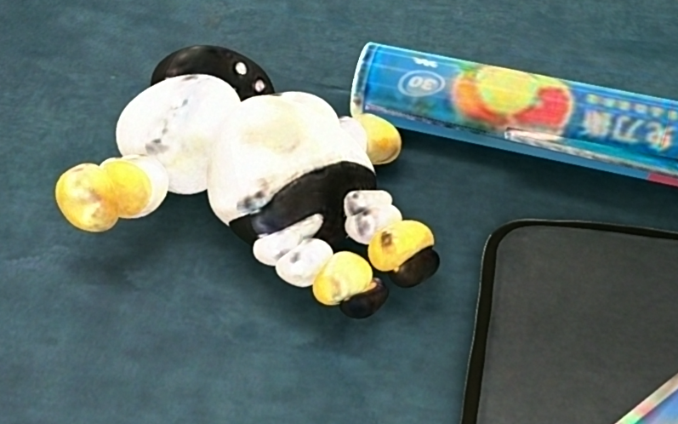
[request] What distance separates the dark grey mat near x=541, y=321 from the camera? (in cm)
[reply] ~44.2 centimetres.
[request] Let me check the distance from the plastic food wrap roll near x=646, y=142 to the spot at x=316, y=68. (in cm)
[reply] ~20.9 centimetres.
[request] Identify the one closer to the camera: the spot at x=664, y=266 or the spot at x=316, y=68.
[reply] The spot at x=664, y=266.
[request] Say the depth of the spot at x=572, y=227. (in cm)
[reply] ~48.7 centimetres.
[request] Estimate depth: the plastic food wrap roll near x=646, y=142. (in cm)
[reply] ~49.5 centimetres.
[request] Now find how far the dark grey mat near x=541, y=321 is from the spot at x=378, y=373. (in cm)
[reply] ~8.5 centimetres.
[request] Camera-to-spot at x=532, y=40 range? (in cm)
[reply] ~61.6 centimetres.
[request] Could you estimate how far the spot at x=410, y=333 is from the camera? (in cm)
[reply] ~44.1 centimetres.
